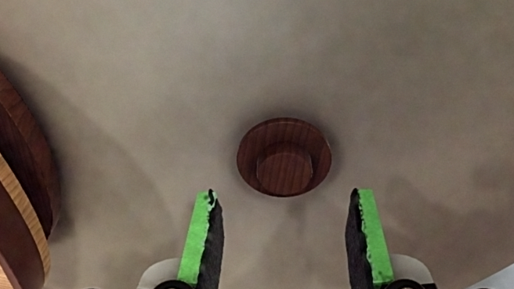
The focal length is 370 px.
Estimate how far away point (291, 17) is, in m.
0.134
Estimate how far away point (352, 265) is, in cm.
10.5
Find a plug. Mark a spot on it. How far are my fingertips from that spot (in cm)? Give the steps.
Where the fingertips would meet: at (288, 209), depth ≈ 12.3 cm
Plug: at (302, 156), depth ≈ 13.9 cm
Forward = object depth - fingertip depth = 13.9 - 12.3 = 1.6 cm
Right of the fingertips ≈ 0.6 cm
Down from the fingertips ≈ -1.6 cm
Total distance = √(forward² + right² + down²) = √(1.6² + 0.6² + (-1.6)²) = 2.3 cm
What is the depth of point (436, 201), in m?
0.178
